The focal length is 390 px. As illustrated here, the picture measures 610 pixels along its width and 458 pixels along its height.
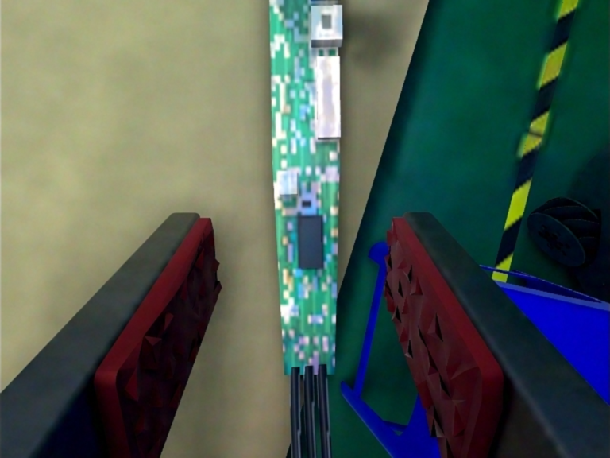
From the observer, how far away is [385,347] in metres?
0.889

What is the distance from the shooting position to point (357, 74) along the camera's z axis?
3.69 inches

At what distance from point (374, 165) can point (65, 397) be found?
76 millimetres

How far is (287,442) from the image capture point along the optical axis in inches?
3.52

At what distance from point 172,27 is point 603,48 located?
1164 mm

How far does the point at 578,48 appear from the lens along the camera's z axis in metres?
0.922

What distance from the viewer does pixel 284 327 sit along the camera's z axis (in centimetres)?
8.8

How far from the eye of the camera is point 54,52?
0.310 ft

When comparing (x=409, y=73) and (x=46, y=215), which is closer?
(x=46, y=215)

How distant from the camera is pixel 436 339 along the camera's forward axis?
4.7 centimetres

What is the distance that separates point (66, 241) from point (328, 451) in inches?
3.00

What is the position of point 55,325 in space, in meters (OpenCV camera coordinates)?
(-0.058, 0.022, 0.091)

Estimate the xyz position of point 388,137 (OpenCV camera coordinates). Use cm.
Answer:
(19.3, -21.1, 91.3)

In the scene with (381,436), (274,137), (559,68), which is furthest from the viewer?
(559,68)

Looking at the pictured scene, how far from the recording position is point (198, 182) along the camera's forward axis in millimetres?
93

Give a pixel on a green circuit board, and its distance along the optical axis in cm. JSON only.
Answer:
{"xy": [304, 331], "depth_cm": 8.8}

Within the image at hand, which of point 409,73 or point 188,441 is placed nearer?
point 188,441

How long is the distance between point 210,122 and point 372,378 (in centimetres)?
88.8
